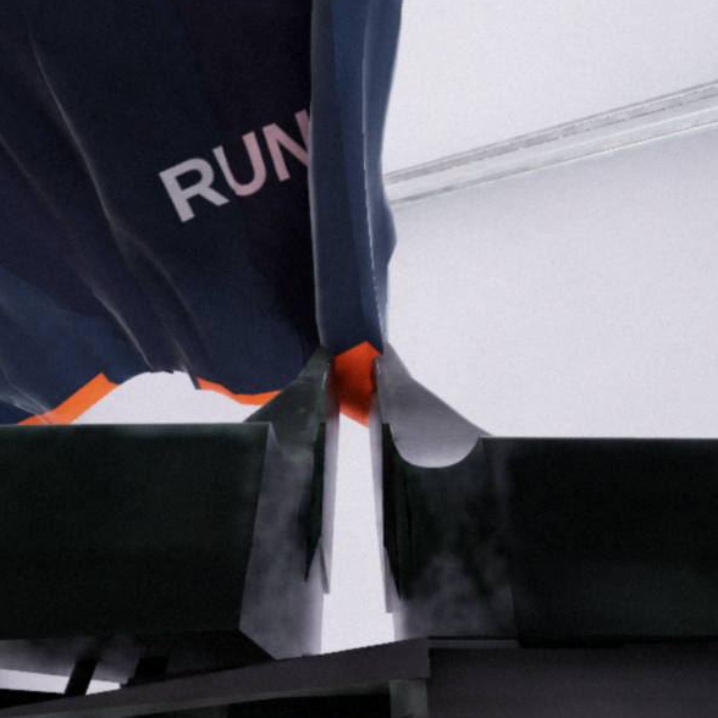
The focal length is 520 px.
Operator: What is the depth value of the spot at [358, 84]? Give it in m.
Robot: approx. 0.118m
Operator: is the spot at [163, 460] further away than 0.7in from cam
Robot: yes
